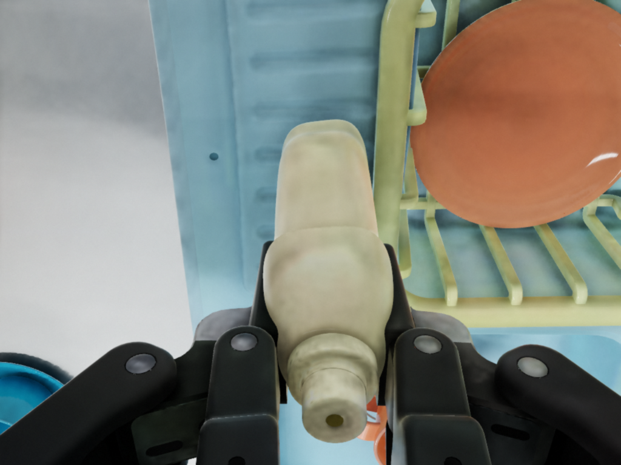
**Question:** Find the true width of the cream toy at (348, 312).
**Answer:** 27mm

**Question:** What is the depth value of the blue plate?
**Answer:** 377mm

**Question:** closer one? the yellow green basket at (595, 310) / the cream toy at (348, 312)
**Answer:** the cream toy

